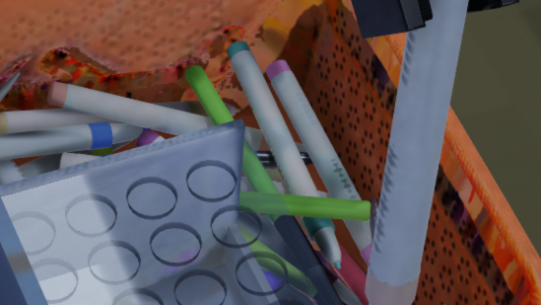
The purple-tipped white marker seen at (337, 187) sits 958 mm from the camera.
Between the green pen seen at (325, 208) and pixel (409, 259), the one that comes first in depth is pixel (409, 259).
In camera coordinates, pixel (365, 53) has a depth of 951 mm.
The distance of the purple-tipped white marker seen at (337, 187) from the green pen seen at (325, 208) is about 24 mm.
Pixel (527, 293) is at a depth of 855 mm.
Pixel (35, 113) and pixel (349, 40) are 137 mm apart.
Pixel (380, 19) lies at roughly 427 mm from the camera.
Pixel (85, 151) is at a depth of 983 mm.
